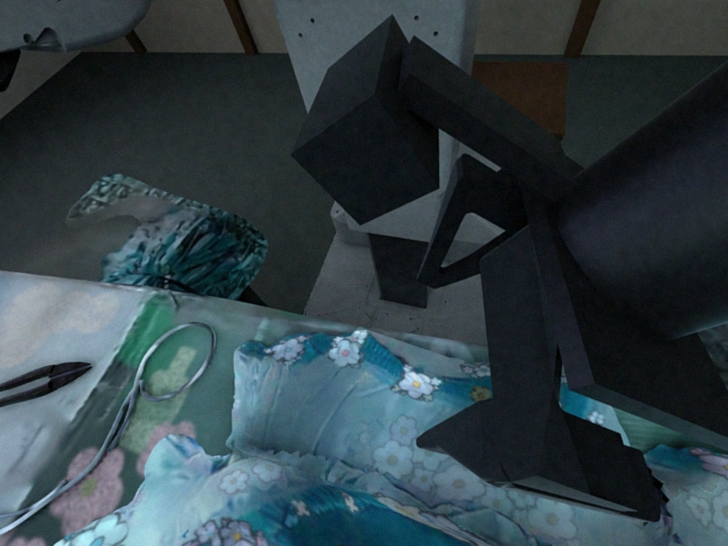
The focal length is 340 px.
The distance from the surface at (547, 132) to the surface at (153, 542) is 16 centimetres.
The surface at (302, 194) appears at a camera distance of 148 centimetres.
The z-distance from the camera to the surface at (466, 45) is 33 centimetres.
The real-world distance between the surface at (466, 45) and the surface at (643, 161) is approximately 32 centimetres.
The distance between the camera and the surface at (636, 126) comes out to 139 centimetres.
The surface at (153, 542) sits 10 centimetres from the camera.
